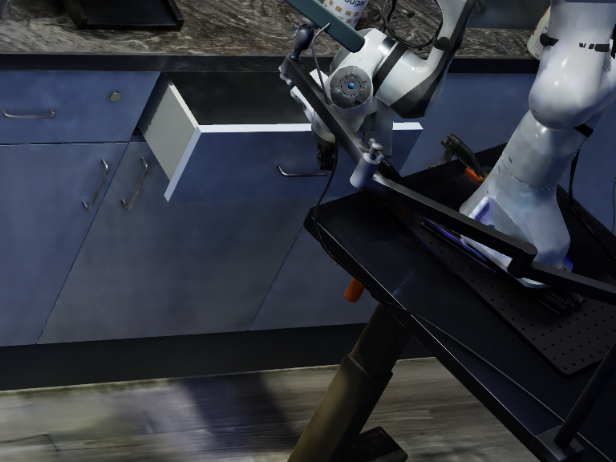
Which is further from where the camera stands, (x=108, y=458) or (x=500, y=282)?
(x=108, y=458)

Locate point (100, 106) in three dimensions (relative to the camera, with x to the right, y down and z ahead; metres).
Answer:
(-0.365, -0.220, 4.355)

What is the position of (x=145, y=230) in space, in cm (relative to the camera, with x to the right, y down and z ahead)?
(-30.6, -0.1, 466.5)

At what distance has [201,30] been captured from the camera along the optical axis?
443.2 cm

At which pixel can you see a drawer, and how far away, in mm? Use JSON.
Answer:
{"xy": [32, 116], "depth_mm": 4253}

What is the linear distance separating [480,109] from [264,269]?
53.5 centimetres

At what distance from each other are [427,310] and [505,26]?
1169mm

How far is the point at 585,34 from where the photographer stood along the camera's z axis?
4.067 meters

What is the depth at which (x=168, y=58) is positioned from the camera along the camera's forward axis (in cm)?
433.8

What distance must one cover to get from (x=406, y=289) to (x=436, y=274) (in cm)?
8.8

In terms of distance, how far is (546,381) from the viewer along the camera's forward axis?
13.621 feet

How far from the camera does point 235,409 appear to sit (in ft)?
16.622

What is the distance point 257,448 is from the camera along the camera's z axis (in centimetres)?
500.4

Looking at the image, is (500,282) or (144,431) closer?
(500,282)

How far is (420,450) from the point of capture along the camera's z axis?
520.9 centimetres

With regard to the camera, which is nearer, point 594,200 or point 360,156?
point 360,156

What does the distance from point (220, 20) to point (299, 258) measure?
660 mm

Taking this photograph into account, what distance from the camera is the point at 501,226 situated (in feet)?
14.010
